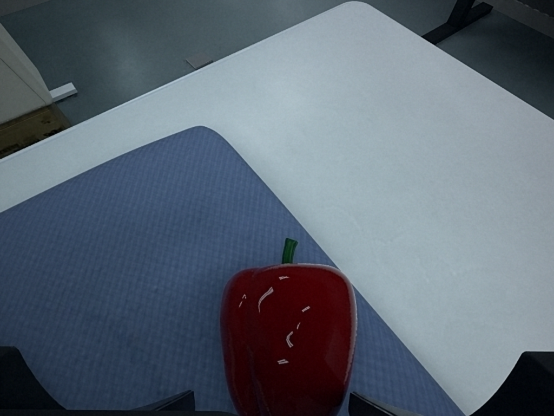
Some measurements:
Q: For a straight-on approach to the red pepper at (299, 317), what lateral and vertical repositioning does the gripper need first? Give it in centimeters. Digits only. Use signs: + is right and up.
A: [1, 4]
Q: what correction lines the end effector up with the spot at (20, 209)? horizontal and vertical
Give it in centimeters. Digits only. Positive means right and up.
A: [-21, 5]
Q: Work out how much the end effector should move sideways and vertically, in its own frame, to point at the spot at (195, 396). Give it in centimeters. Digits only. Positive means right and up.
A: [-5, -4]
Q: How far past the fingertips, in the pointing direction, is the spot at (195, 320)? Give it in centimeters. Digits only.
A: 6
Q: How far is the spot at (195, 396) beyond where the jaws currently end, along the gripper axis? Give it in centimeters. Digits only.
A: 3
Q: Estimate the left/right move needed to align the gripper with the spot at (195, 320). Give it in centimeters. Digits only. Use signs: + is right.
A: -5
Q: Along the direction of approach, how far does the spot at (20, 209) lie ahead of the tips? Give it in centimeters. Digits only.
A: 13
